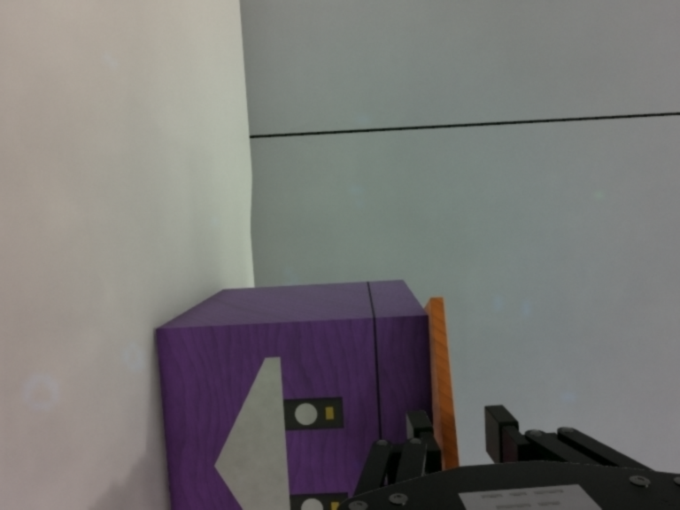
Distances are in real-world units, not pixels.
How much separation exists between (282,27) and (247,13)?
0.101 ft

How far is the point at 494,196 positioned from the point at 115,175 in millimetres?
340

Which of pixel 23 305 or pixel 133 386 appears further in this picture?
pixel 133 386

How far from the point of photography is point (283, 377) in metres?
0.219

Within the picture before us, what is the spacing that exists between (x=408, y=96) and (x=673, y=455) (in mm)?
386

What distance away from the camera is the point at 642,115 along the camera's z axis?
45.3 centimetres

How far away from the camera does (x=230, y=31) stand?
399 millimetres

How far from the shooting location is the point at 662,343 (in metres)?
0.466

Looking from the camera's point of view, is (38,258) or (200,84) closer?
(38,258)

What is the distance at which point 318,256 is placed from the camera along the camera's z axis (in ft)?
1.528

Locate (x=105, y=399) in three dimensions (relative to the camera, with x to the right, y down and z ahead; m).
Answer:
(-0.076, 0.047, 0.176)

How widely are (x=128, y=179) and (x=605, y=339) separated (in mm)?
417

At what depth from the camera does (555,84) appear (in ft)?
1.472

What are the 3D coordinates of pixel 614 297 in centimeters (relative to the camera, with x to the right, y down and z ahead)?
(23.5, 3.7, 46.4)

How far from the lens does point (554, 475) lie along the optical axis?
0.459 feet

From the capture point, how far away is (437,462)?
0.549 feet

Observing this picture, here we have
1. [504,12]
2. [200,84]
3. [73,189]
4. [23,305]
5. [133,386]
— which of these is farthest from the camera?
[504,12]
